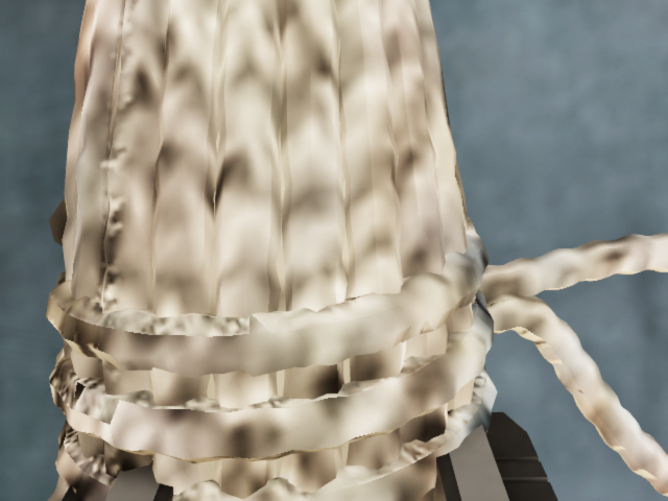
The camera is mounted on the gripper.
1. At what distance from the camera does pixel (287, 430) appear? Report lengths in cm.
about 7.7 cm
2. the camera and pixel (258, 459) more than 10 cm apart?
nope
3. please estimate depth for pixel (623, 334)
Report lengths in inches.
about 6.9 in
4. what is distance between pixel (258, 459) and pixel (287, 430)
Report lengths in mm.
about 5 mm
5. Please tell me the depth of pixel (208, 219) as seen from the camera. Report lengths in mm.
about 80 mm
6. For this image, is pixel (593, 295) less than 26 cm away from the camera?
yep
